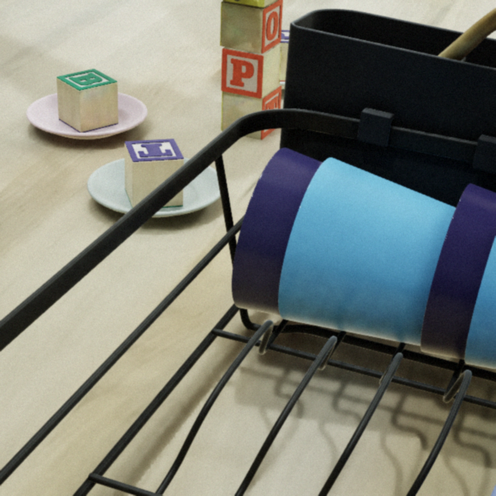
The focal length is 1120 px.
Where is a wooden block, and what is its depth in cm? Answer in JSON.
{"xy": [80, 111], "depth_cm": 71.9}
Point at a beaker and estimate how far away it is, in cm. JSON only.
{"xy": [464, 284], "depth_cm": 43.4}
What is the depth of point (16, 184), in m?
0.67
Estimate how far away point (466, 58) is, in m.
0.54
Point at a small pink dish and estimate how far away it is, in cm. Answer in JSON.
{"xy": [43, 108], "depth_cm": 75.0}
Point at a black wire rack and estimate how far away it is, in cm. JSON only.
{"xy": [326, 353], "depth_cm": 42.0}
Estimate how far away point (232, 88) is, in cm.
72.6
